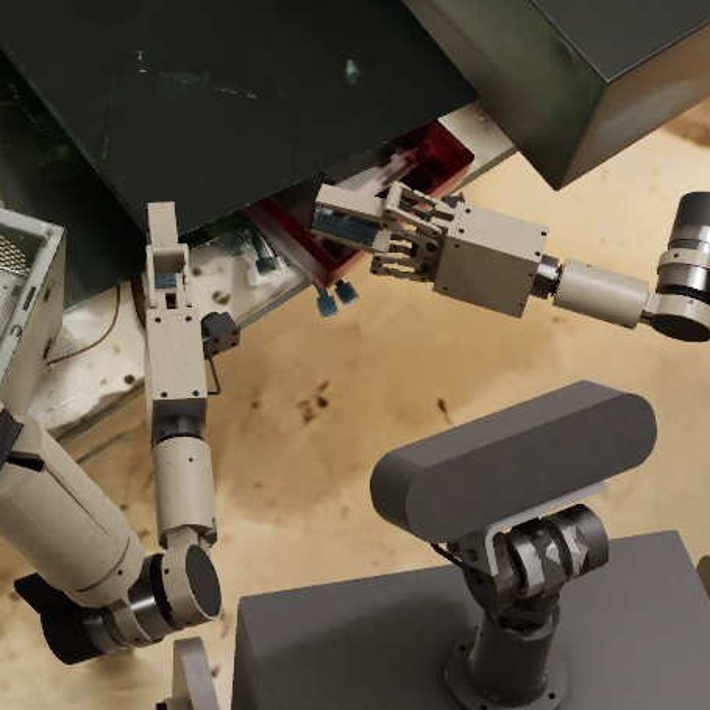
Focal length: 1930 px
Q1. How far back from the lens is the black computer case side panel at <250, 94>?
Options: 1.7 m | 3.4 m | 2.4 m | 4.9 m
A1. 1.7 m

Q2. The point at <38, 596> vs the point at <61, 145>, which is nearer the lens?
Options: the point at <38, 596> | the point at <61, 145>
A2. the point at <38, 596>

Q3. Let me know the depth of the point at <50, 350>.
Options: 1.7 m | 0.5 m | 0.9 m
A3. 1.7 m

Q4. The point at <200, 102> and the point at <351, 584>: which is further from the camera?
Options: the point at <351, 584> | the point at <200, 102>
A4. the point at <200, 102>

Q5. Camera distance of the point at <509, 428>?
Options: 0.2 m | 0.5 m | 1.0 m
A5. 1.0 m

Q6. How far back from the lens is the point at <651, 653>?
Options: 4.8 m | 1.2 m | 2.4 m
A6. 1.2 m

